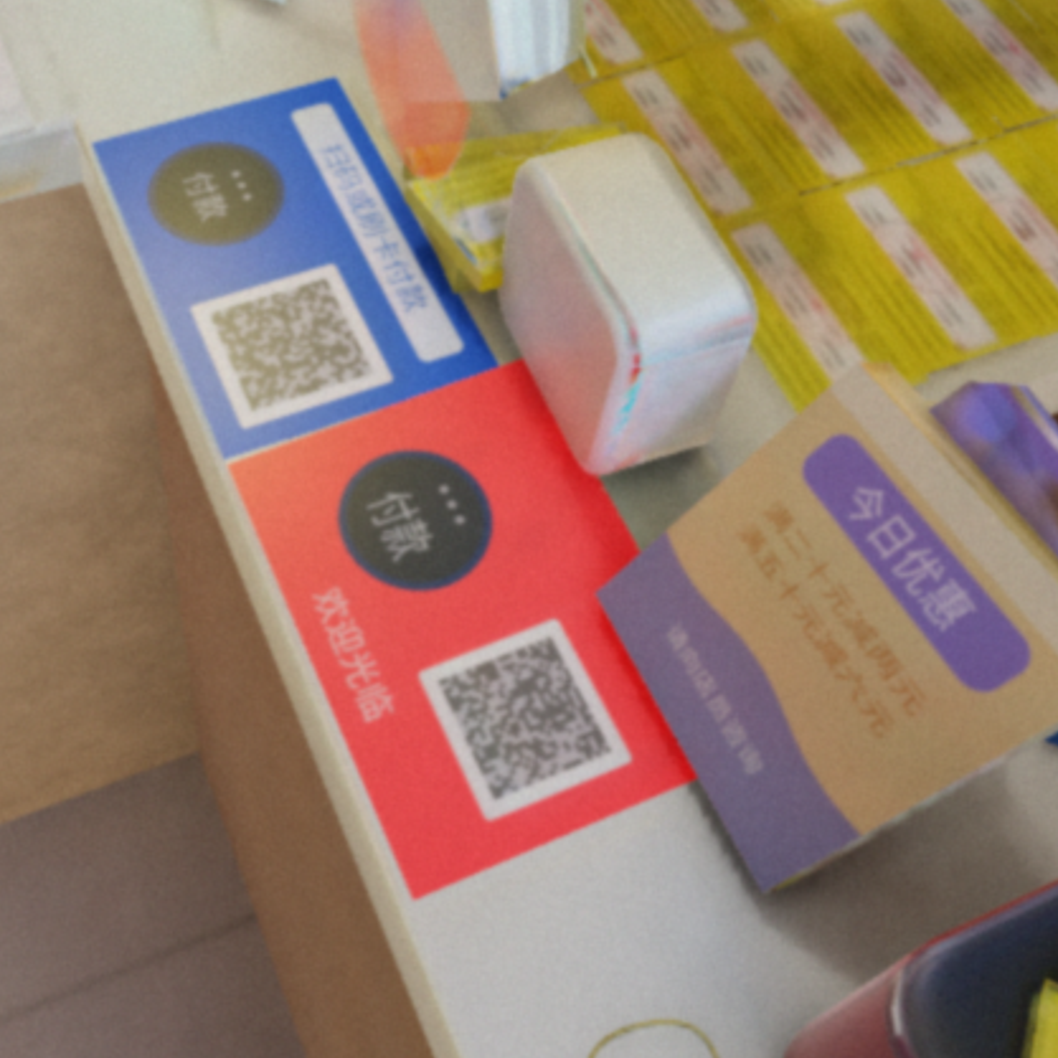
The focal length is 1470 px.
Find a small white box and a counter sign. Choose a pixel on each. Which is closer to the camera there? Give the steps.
Small white box: pixel (630, 252), depth: about 46.2 cm
Counter sign: pixel (922, 660), depth: about 39.5 cm
Depths: 39.5 < 46.2
Closer to the camera: counter sign
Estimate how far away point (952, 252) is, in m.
0.579
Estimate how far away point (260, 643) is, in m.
0.716
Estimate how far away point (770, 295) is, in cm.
56.4
